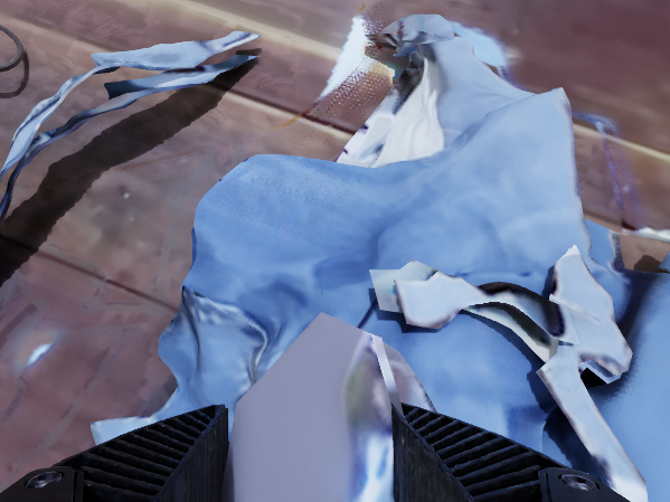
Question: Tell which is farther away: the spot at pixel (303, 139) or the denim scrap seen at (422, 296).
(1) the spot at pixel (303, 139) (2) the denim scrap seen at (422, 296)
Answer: 1

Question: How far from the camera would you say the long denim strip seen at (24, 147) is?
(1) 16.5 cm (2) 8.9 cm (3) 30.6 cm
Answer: 1

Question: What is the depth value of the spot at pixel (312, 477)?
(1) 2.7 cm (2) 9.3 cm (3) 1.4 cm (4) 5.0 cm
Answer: 2

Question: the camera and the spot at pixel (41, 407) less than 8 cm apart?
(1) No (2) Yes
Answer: 1

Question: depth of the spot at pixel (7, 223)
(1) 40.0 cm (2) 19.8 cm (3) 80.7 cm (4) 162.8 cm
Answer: 2

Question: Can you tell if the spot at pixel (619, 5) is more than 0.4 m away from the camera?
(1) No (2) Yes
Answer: 1

